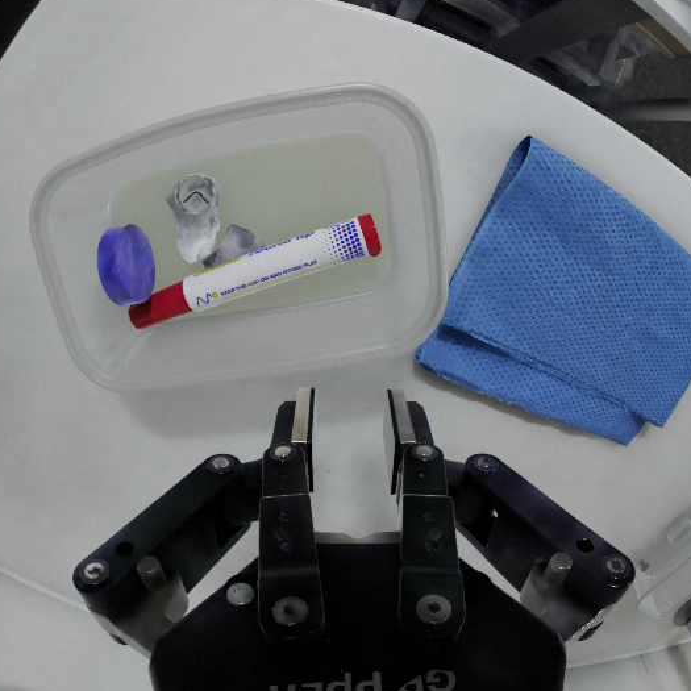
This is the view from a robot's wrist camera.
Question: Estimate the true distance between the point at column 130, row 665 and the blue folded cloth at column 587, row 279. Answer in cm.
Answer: approximately 53.9 centimeters

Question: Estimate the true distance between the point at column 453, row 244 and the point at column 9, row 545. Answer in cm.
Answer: approximately 50.7 centimeters

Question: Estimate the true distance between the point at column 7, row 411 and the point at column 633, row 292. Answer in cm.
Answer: approximately 43.7 centimeters

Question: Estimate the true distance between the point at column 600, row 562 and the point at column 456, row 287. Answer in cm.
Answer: approximately 15.8 centimeters

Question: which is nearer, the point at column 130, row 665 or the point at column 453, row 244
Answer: the point at column 453, row 244

